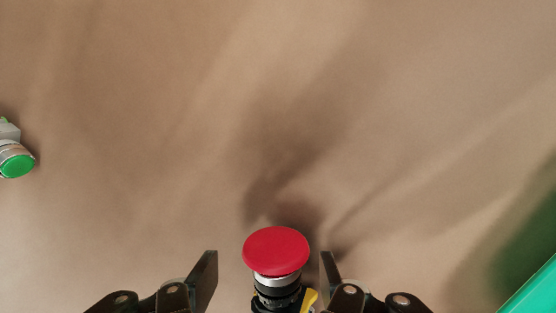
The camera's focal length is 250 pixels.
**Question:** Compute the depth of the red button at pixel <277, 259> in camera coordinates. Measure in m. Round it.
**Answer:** 0.13 m

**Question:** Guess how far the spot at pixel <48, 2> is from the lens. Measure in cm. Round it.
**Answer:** 18 cm

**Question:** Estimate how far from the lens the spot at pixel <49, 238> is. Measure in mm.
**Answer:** 264 mm

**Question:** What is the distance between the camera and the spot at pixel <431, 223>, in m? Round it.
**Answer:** 0.13 m

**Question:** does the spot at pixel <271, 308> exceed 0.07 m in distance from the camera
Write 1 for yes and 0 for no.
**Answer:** 1

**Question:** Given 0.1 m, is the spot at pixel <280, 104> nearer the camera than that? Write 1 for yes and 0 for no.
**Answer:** 0

